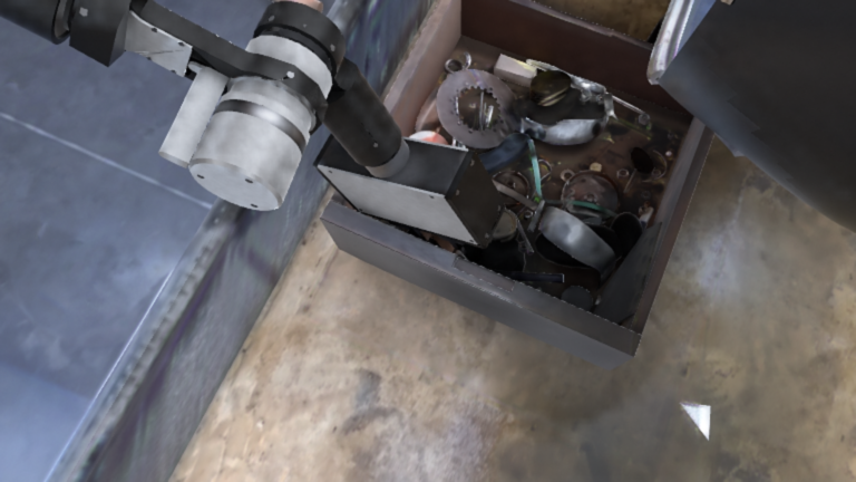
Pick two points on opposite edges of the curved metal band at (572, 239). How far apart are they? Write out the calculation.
Actual size ≈ 9.2 cm
Edges: (543, 212), (610, 275)
Apparent size = sqrt((610 - 543)^2 + (275 - 212)^2) = 92 px
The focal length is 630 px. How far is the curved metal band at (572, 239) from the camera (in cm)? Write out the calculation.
Distance = focal length * actual size / apparent size = 630 * 9.2 / 92 = 63.0 cm
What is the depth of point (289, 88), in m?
0.356
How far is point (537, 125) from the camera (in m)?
0.661
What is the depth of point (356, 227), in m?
0.571
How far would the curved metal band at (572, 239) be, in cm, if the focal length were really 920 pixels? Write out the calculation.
Distance = focal length * actual size / apparent size = 920 * 9.2 / 92 = 92.0 cm
